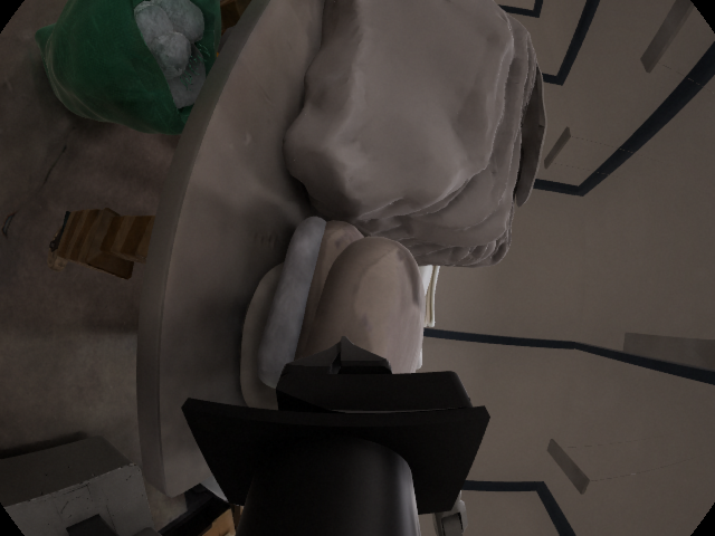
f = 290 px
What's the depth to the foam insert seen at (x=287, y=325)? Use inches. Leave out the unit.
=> 10.8
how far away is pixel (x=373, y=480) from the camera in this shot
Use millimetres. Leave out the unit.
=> 66
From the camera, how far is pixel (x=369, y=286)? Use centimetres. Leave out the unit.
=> 22.4
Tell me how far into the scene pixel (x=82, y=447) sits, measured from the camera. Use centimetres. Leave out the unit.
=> 46.3
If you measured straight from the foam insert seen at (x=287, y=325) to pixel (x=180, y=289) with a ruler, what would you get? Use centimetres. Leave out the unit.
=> 10.9
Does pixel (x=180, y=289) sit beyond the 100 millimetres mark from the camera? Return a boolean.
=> true
